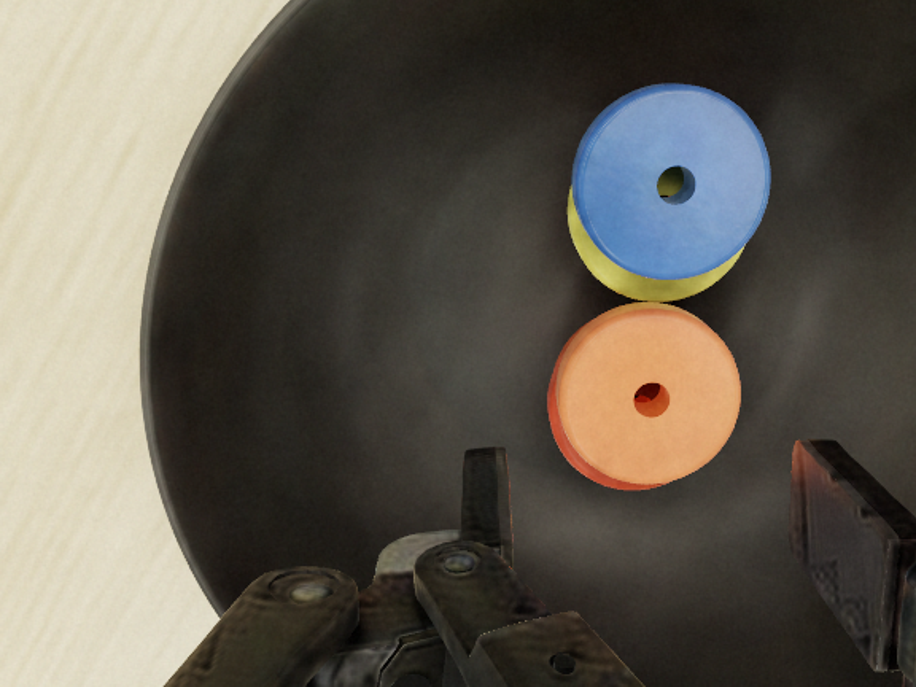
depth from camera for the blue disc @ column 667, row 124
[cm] 17.3 centimeters
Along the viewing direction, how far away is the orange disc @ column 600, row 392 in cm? 18.7 centimeters
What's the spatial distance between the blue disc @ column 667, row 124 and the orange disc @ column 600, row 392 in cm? 5.4 centimeters
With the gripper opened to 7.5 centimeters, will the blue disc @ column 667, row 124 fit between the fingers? yes
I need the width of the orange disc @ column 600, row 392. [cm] 3.7 centimeters
